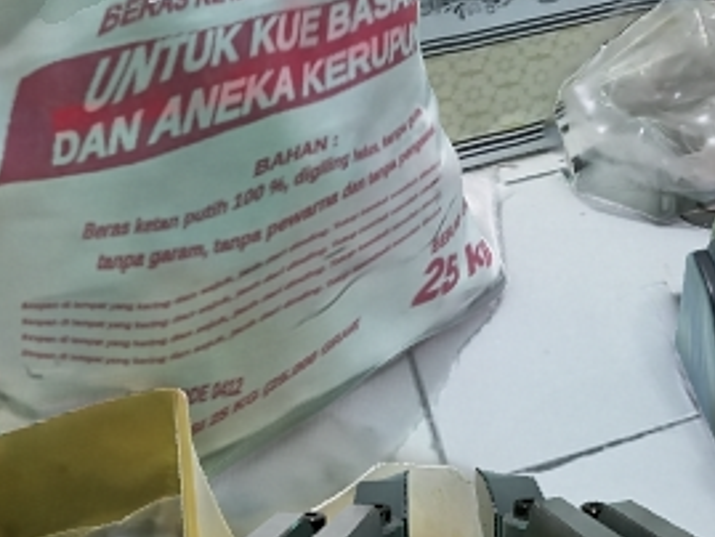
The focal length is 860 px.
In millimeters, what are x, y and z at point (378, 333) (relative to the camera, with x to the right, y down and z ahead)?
(13, 40, 525)

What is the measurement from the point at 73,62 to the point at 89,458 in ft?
0.68

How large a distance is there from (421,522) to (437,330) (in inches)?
6.92

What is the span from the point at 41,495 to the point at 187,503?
13.6 cm

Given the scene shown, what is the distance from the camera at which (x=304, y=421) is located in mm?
546

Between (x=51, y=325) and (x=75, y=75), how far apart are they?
0.13 metres

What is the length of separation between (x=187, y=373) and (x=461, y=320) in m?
0.22

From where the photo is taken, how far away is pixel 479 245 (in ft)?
1.89

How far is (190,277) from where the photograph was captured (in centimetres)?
41.5

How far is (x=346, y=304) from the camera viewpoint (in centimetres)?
47.2

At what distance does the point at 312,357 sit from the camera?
0.47 meters

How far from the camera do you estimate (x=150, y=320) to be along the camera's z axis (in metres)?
0.43

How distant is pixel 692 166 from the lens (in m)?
0.64

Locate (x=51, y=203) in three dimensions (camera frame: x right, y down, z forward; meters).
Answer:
(-0.149, -0.031, 0.399)

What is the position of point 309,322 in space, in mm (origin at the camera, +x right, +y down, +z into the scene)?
(-26, 29, 454)

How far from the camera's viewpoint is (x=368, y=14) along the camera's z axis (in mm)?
419

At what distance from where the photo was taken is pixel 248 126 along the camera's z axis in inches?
15.42
